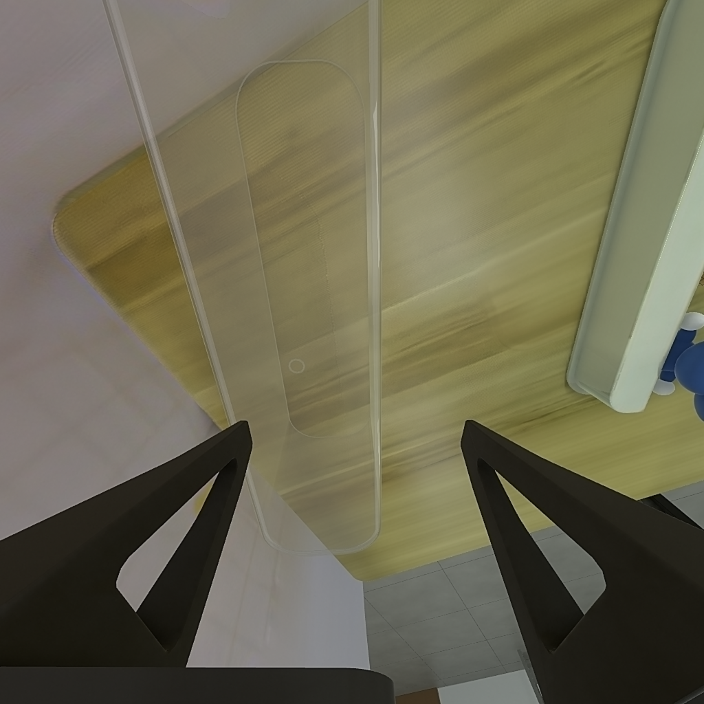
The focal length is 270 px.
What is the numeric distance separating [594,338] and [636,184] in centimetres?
12.5

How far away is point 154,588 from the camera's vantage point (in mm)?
76

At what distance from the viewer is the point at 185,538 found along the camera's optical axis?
8.4 centimetres

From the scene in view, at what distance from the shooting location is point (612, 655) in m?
0.050

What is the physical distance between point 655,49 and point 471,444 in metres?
0.291

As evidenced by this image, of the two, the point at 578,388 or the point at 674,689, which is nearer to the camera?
the point at 674,689

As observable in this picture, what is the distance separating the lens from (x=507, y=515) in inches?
3.46

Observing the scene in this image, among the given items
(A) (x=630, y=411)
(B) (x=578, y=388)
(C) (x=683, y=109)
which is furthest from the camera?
(B) (x=578, y=388)

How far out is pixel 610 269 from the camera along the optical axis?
22.8 cm

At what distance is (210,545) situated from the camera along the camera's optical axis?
3.27 inches

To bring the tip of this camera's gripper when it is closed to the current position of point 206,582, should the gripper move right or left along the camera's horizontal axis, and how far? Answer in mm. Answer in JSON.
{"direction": "left", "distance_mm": 46}

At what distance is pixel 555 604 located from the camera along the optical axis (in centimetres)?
7.3

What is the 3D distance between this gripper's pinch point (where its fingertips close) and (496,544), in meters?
0.060

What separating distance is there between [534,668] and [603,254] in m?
0.286

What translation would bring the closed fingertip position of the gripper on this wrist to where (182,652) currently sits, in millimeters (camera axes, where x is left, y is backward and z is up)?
(47, 41, -47)

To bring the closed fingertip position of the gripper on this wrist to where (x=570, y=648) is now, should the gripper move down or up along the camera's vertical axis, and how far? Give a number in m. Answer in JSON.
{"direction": "down", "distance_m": 0.033}

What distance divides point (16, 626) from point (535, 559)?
113mm

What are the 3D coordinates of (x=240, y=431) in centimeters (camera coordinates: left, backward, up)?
(4.3, -10.2, -3.1)

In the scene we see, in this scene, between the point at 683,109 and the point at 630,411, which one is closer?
the point at 683,109

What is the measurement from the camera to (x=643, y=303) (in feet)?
0.676

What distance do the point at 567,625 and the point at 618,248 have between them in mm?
271

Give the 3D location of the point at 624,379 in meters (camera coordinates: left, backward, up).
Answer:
(-0.241, -0.235, -0.024)

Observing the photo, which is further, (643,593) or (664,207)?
(664,207)

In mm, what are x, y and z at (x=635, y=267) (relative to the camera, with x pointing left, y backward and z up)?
(-222, -208, 66)

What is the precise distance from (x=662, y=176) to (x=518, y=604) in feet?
0.913

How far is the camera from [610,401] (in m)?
0.245

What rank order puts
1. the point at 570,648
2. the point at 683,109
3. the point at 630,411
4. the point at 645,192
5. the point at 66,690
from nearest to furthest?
the point at 66,690 < the point at 570,648 < the point at 683,109 < the point at 645,192 < the point at 630,411
